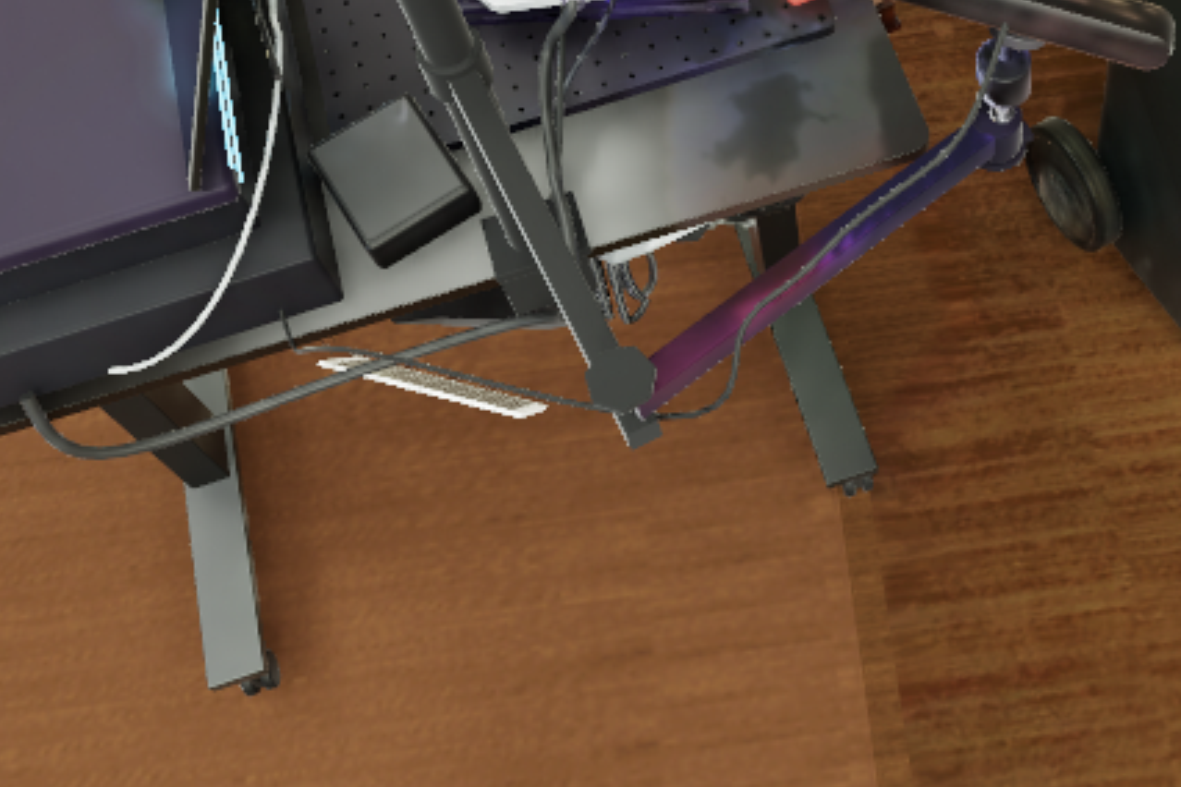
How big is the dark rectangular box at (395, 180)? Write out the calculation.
True span ≈ 11.9 cm
Edge pixels: (357, 120), (433, 240)
Apparent span = sqrt((433 - 357)^2 + (240 - 120)^2) = 142 px
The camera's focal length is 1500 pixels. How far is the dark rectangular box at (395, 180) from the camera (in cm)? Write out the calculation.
Distance = focal length * true span / apparent span = 1500 * 11.9 / 142 = 125.7 cm
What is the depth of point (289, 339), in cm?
121.4
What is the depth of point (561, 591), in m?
1.937
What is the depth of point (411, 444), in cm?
205.2
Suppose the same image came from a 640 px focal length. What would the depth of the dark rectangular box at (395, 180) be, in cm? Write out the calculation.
Distance = focal length * true span / apparent span = 640 * 11.9 / 142 = 53.6 cm
